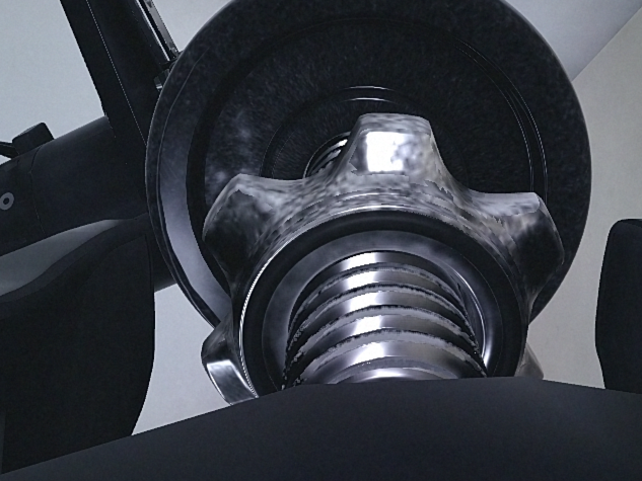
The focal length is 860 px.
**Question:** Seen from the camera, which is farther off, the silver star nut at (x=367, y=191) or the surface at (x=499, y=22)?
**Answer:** the surface at (x=499, y=22)

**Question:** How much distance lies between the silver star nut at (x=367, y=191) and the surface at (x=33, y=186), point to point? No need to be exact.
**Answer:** roughly 7 inches

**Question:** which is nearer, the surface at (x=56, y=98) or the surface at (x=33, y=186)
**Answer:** the surface at (x=33, y=186)

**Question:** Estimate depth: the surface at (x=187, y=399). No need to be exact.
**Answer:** roughly 34 inches

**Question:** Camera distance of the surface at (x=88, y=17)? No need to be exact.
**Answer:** roughly 9 inches

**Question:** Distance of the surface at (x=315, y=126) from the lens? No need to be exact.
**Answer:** roughly 7 inches

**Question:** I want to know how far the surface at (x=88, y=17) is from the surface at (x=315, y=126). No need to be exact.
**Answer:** roughly 4 inches

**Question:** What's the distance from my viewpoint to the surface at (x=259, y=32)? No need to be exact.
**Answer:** roughly 7 inches

